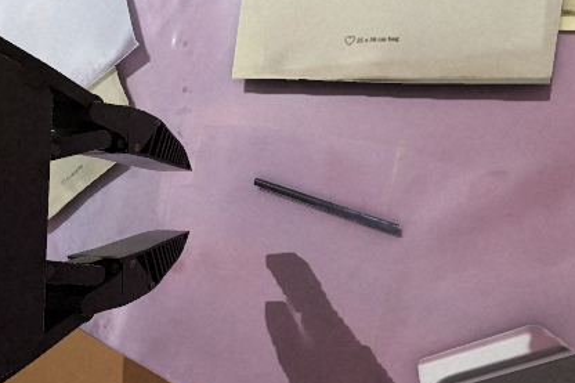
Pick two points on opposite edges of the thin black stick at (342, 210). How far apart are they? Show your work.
Physical size ≈ 13.9 cm
Edges: (254, 181), (399, 229)
Apparent size = sqrt((399 - 254)^2 + (229 - 181)^2) = 153 px
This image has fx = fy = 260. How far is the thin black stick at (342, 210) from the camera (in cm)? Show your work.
Distance from the camera = focal length * physical size / apparent size = 260 * 13.9 / 153 = 23.6 cm
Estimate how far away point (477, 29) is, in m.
0.20
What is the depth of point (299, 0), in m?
0.25
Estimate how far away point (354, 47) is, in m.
0.23
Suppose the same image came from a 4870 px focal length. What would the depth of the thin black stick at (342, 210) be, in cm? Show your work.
Distance from the camera = focal length * physical size / apparent size = 4870 * 13.9 / 153 = 442.4 cm
